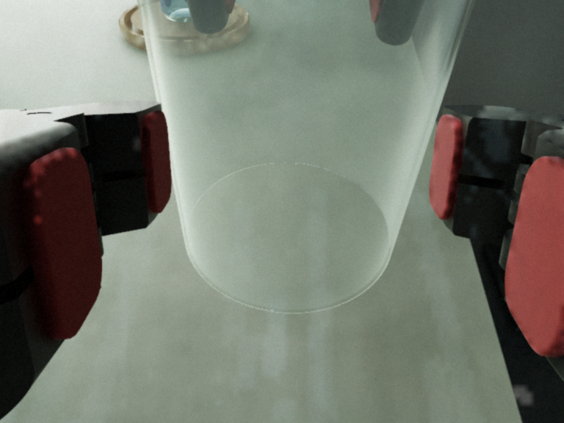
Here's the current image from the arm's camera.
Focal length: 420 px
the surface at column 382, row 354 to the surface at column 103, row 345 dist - 157 millimeters
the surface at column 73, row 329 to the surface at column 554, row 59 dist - 1948 millimeters
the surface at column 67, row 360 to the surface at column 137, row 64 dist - 364 millimeters
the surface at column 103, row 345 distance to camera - 235 millimeters
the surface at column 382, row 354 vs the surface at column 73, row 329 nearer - The surface at column 73, row 329
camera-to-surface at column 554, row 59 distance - 1589 millimeters
